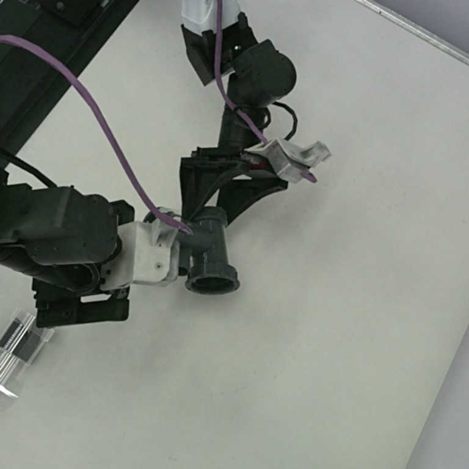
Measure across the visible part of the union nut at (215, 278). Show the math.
Actual size ~ 6.3 cm
Edges: (187, 278), (237, 278)
Size in pixels = 237 - 187 = 50 px
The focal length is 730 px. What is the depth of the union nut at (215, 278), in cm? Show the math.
Depth = focal length * actual size / size in pixels = 730 * 6.3 / 50 = 92.0 cm
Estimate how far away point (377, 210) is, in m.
1.133
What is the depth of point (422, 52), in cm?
125.5
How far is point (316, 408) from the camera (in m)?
1.009
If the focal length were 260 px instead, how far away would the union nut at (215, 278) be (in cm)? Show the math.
Depth = focal length * actual size / size in pixels = 260 * 6.3 / 50 = 32.8 cm
